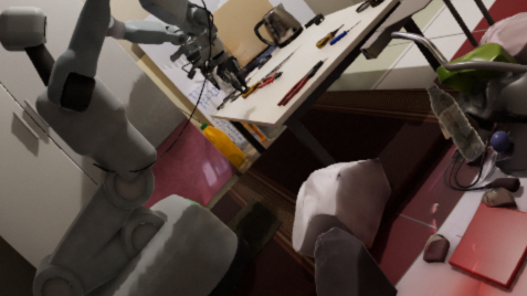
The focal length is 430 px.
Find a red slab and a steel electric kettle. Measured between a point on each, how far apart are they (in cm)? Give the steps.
Red slab: at (506, 251), depth ≈ 72.2 cm
Steel electric kettle: at (284, 21), depth ≈ 192.1 cm
Difference in the image plane ≈ 82.7 cm
Depth difference = 192.1 - 72.2 = 119.9 cm
Straight-line distance = √(difference in the image plane² + depth difference²) = √(82.7² + 119.9²) = 145.7 cm
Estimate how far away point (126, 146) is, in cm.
117.8
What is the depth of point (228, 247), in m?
1.158
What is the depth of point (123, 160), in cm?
117.0
